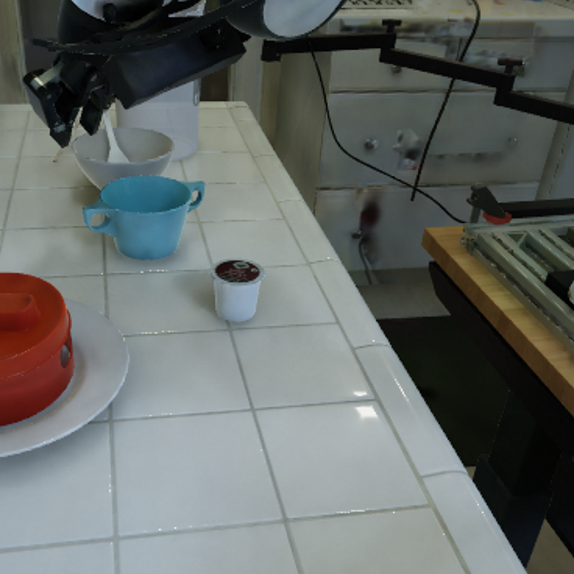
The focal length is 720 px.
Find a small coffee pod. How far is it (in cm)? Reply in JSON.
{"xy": [242, 276], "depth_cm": 65.4}
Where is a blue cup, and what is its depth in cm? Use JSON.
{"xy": [148, 203], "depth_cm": 80.8}
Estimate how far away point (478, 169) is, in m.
2.303
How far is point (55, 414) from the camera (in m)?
0.531
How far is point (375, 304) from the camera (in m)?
2.449
